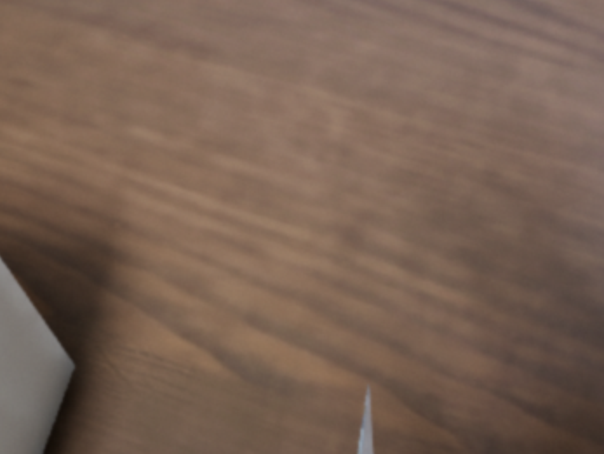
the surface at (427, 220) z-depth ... 345 mm
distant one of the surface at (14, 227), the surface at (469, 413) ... the surface at (14, 227)
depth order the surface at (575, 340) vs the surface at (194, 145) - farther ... the surface at (194, 145)
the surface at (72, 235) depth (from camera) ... 352 mm
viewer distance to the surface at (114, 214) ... 357 mm
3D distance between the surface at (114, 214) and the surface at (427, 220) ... 128 mm
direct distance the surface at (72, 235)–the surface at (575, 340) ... 201 mm
